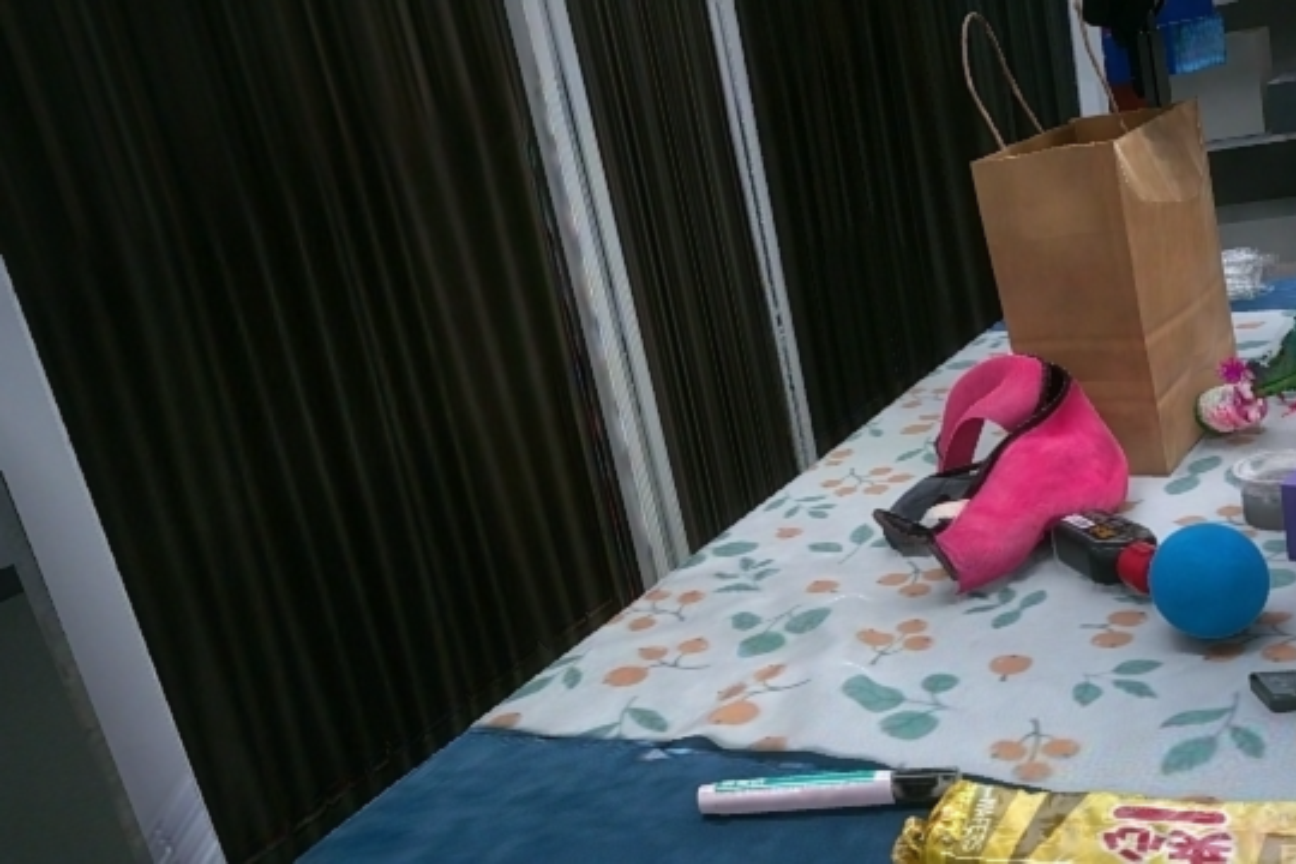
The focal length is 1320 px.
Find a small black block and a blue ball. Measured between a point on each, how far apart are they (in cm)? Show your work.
Small black block: at (1275, 690), depth ~ 65.6 cm
Blue ball: at (1215, 579), depth ~ 70.9 cm
Offset in the image plane ~ 5.0 cm
Depth offset = 70.9 - 65.6 = 5.3 cm
Straight-line distance = sqrt(offset in the image plane**2 + depth offset**2) = sqrt(5.0**2 + 5.3**2) = 7.3 cm
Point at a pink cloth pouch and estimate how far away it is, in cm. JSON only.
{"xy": [1057, 447], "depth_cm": 92.4}
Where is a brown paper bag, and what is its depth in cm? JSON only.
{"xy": [1110, 308], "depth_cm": 97.0}
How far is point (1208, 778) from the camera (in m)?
0.617
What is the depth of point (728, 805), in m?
0.666
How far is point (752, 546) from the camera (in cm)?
102.8
